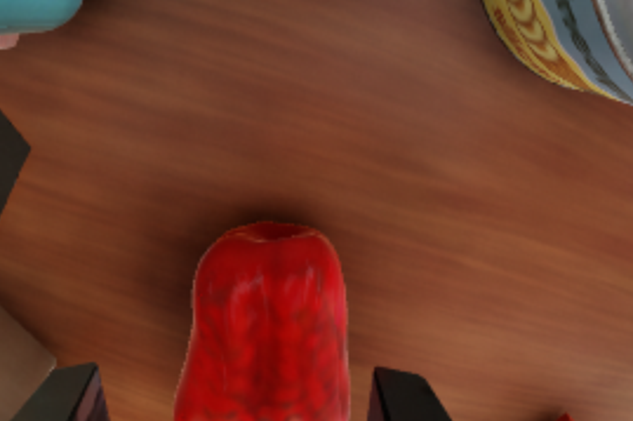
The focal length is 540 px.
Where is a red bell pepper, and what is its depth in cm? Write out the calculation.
Pixel: (243, 410)
Edges: (190, 338), (348, 363)
Size in the image = sqrt((348 - 190)^2 + (363 - 338)^2) = 160 px
True size: about 3.8 cm
Distance from the camera = focal length * true size / size in the image = 540 * 3.8 / 160 = 12.8 cm
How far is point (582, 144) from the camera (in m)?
0.14
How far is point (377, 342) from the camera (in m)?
0.16
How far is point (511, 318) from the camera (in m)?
0.16
